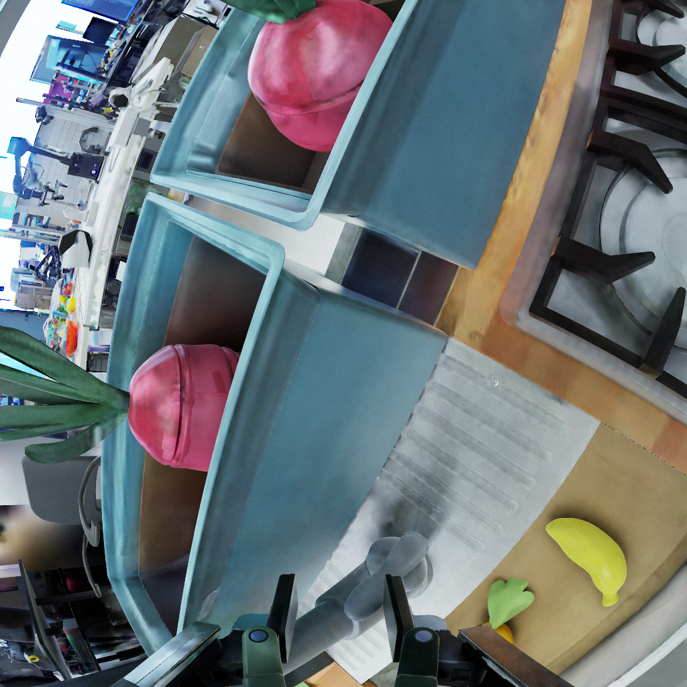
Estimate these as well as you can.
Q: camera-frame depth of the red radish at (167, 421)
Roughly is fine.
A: about 10 cm
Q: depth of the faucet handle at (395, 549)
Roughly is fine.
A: about 16 cm
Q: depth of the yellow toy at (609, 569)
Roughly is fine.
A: about 17 cm
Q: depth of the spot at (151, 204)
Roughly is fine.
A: about 12 cm
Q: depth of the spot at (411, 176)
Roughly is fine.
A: about 8 cm
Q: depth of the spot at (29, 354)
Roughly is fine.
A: about 8 cm
